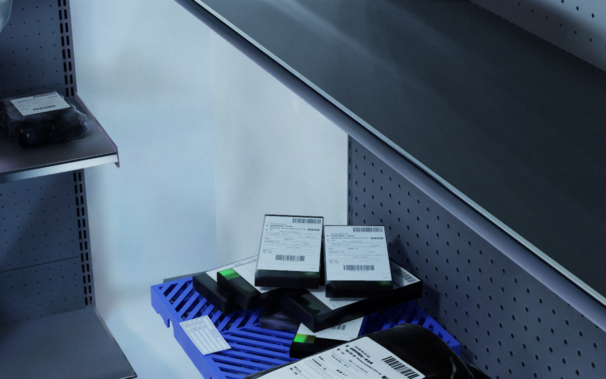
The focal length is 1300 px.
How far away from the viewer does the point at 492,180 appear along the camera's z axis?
1.004 m

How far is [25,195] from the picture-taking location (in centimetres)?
244.8

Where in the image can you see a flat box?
(279, 265)

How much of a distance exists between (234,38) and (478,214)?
466 mm

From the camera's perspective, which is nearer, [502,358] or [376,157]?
[502,358]

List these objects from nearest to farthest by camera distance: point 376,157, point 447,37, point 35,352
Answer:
1. point 447,37
2. point 376,157
3. point 35,352

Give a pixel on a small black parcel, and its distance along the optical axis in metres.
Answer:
(52,120), 2.192 metres

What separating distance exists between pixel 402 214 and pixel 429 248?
0.073 m

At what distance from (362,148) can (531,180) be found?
0.804 meters

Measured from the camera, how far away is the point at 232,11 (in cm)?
139.6

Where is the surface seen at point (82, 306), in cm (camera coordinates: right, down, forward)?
(-44.0, 23.4, 259.7)

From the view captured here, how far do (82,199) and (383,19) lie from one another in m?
1.256

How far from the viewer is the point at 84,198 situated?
8.268 ft

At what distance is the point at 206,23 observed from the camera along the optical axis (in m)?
1.399

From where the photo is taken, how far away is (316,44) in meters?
1.301

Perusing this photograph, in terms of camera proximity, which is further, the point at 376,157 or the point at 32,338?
the point at 32,338

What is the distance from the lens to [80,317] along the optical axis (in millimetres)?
2568

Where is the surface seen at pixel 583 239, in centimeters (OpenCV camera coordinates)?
(19.7, 3.5, 91.5)

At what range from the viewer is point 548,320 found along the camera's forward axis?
1.455 metres
